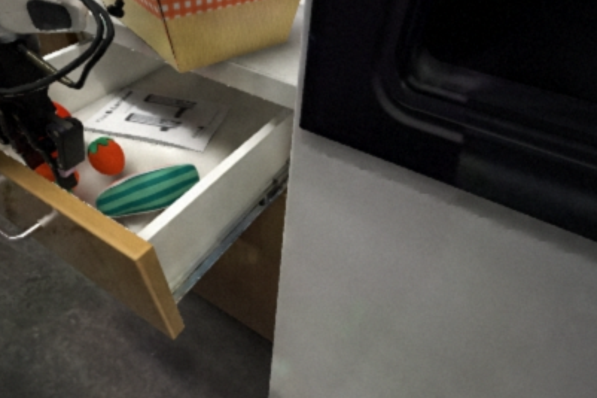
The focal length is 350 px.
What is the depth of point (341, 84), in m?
0.17
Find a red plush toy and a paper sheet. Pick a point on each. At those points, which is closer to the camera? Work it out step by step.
Red plush toy: pixel (103, 149), depth ≈ 46.1 cm
Paper sheet: pixel (183, 114), depth ≈ 60.1 cm
Depths: 46.1 < 60.1
Closer: red plush toy
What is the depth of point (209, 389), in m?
0.99
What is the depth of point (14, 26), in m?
0.29
